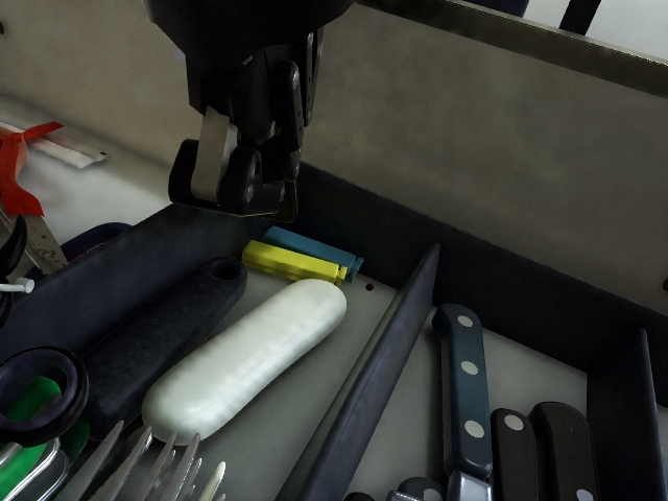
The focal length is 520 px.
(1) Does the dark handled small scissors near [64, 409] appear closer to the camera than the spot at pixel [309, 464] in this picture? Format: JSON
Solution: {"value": true}
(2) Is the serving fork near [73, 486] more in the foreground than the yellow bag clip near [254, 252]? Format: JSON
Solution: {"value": true}
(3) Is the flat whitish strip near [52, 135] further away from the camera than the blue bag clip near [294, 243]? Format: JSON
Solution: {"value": true}
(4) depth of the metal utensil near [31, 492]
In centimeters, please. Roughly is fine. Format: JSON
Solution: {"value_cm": 15}
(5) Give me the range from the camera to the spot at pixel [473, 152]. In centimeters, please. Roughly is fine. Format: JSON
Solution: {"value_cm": 28}
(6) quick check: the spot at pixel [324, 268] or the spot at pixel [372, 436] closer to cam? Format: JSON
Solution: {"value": "spot at pixel [372, 436]"}
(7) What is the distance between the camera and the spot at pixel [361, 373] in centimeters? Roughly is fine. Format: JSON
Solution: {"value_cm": 19}
